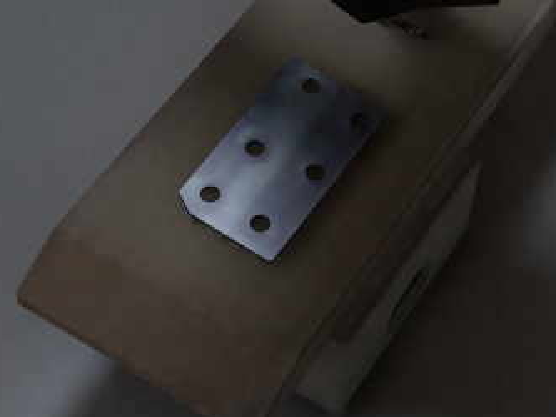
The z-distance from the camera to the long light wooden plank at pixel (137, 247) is 436 millimetres.
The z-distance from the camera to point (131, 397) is 480 millimetres.
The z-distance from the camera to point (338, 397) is 466 millimetres.
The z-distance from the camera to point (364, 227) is 440 millimetres.
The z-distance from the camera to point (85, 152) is 531 millimetres.
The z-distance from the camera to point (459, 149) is 468 millimetres.
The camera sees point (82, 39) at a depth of 558 millimetres.
